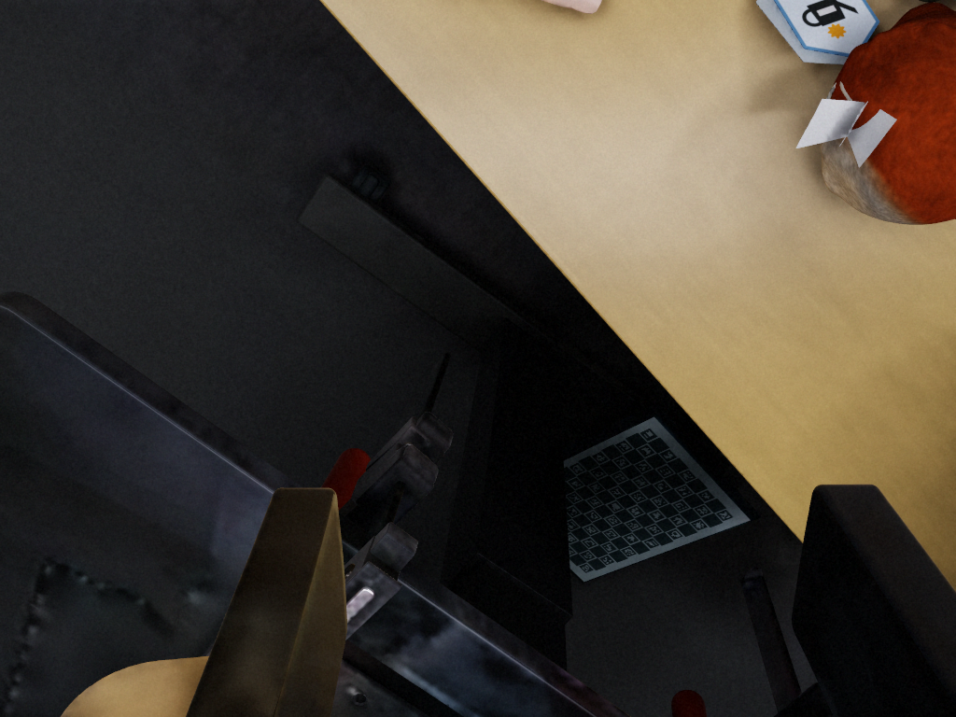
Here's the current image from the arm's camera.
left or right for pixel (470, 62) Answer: left
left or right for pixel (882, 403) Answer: right
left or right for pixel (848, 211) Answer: right
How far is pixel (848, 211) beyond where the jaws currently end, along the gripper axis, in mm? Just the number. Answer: 293
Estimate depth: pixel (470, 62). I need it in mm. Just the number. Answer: 384
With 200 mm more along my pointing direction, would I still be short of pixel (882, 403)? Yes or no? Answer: Yes.
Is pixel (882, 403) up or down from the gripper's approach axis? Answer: down
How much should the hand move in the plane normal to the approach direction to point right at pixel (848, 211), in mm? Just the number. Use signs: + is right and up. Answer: [151, -31]
